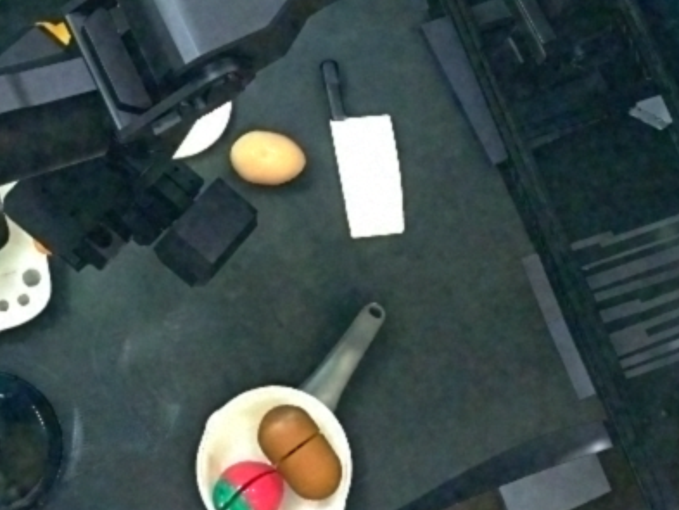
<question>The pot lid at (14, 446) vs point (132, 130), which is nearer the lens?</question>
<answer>Of the pot lid at (14, 446) and point (132, 130), the camera is closer to point (132, 130).</answer>
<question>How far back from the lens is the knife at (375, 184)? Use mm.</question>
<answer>The depth of the knife at (375, 184) is 917 millimeters.</answer>
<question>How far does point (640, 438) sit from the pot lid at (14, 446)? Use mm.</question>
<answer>Going straight from the pot lid at (14, 446) to point (640, 438) covers 488 millimeters.</answer>
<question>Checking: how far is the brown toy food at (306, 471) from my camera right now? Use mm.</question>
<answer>In camera coordinates, the brown toy food at (306, 471) has a depth of 806 millimeters.</answer>
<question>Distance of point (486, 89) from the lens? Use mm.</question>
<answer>Seen from the camera, point (486, 89) lies at a depth of 945 millimeters.</answer>
